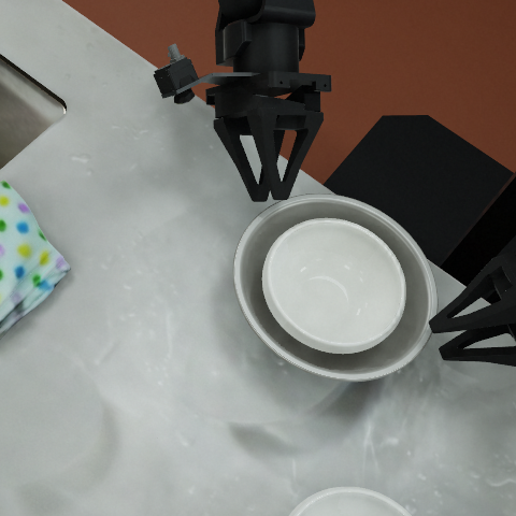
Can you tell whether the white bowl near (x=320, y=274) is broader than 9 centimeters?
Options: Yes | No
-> Yes
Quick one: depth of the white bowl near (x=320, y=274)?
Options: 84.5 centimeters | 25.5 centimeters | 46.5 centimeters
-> 84.5 centimeters
